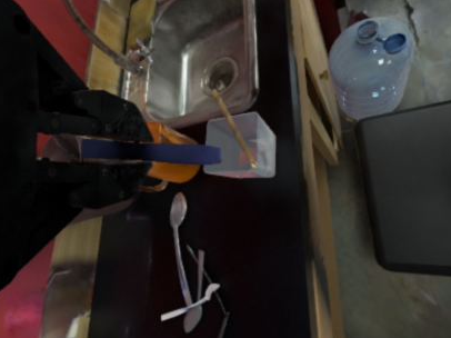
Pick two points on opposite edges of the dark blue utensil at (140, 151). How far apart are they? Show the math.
Actual span: about 12.3 cm
Endpoints: (81, 148), (220, 156)
Span in the image = sqrt((220 - 81)^2 + (156 - 148)^2) = 139 px
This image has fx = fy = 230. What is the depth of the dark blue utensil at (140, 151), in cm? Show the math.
Distance from the camera = focal length * actual span / span in the image = 230 * 12.3 / 139 = 20.4 cm
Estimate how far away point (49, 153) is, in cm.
45.2
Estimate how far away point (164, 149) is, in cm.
20.8
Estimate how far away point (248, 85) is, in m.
0.400
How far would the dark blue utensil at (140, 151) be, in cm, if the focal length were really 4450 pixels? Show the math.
Distance from the camera = focal length * actual span / span in the image = 4450 * 12.3 / 139 = 393.8 cm
